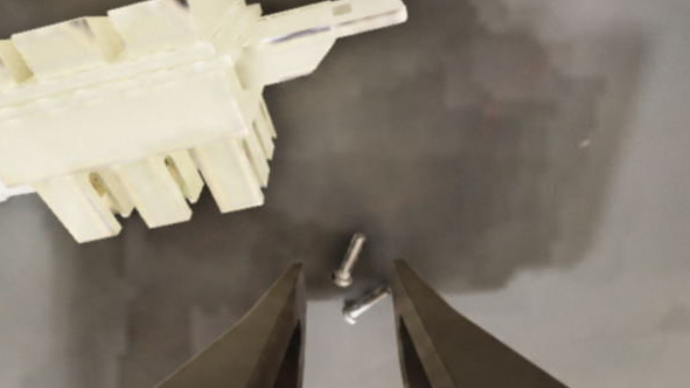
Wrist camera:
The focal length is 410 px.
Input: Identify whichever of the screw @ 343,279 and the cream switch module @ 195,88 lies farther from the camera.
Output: the screw
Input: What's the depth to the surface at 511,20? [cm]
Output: approximately 9.0 cm
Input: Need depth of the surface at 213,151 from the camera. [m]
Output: approximately 0.073 m
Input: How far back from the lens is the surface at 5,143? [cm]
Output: approximately 6.9 cm
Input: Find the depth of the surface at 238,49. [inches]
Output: approximately 2.5 in
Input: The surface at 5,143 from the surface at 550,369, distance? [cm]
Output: approximately 17.0 cm
